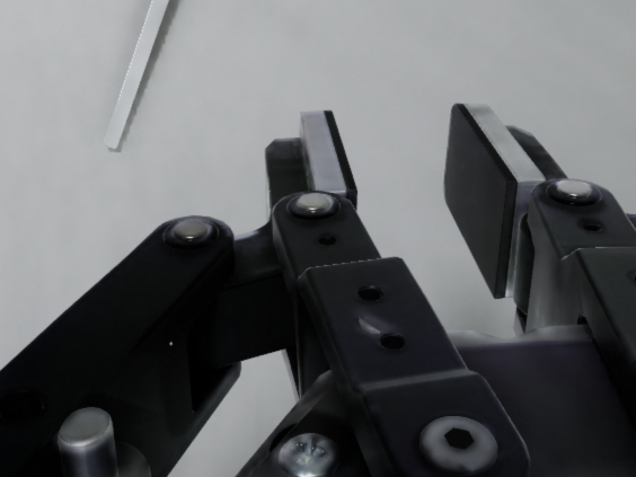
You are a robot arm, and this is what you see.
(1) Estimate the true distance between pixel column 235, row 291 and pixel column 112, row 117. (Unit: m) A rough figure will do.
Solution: 0.14 m.
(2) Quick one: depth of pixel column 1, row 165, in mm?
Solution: 232 mm.
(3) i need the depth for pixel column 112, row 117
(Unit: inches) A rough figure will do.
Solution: 9 in.
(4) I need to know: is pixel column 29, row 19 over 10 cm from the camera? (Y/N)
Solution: Y.
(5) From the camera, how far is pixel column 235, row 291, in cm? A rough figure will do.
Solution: 12 cm.
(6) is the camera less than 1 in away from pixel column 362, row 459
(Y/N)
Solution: N.
